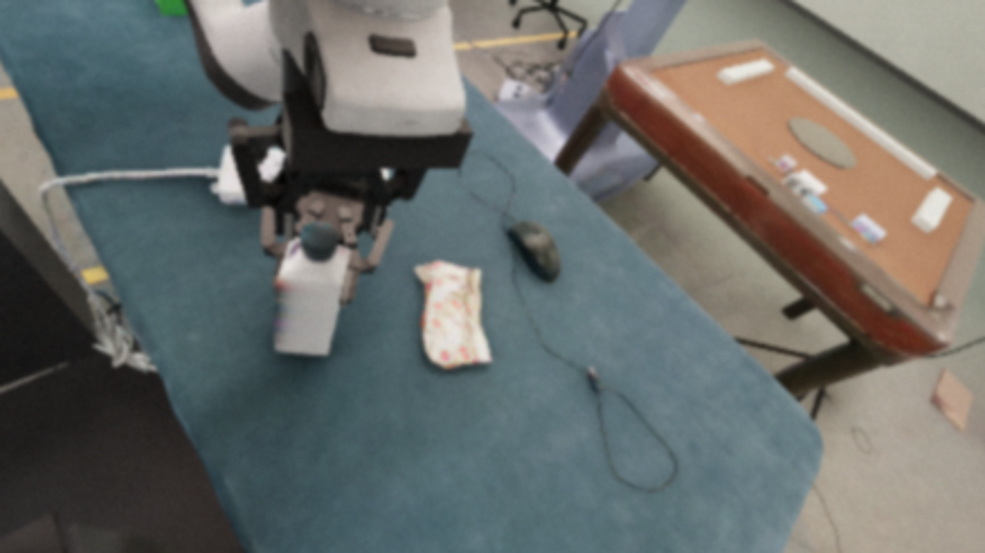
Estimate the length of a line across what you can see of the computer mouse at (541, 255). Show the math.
Actual span ≈ 11.3 cm
Edge pixels: (520, 220), (556, 278)
Span in the image = √((556 − 520)² + (278 − 220)²) = 68 px
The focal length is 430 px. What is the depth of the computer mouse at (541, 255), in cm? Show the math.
Distance from the camera = focal length × actual span / span in the image = 430 × 11.3 / 68 = 71.5 cm
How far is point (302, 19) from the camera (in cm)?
18.6
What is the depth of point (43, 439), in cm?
82.5
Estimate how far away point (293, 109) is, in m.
0.191
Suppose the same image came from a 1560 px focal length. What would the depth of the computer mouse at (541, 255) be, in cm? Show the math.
Distance from the camera = focal length × actual span / span in the image = 1560 × 11.3 / 68 = 259.2 cm
